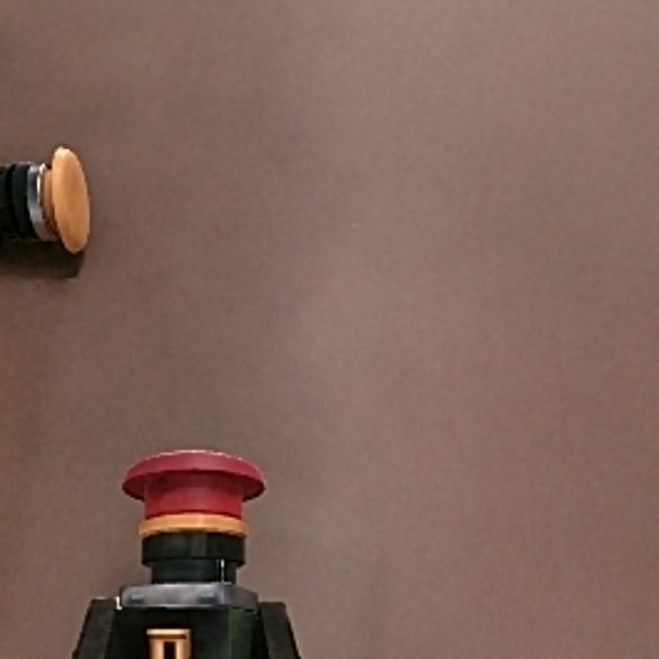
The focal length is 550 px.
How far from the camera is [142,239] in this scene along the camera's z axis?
0.27 m

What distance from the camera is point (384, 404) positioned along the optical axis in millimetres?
249

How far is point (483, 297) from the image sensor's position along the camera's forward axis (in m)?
0.29

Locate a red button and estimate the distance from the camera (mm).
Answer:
(190, 645), 103 mm

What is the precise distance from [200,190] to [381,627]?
216mm

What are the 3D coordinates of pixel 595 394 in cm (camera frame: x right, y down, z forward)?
(10.8, 3.5, 27.4)

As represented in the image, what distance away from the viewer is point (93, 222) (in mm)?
266

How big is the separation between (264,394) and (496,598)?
12.4 centimetres

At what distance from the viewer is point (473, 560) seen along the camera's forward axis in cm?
22.0

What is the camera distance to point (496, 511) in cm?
23.4

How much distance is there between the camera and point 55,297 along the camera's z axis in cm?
24.0

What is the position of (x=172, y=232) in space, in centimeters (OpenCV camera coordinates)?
(-7.8, -4.1, 27.2)

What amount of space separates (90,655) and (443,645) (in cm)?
15.0

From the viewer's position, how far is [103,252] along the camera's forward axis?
0.847 feet
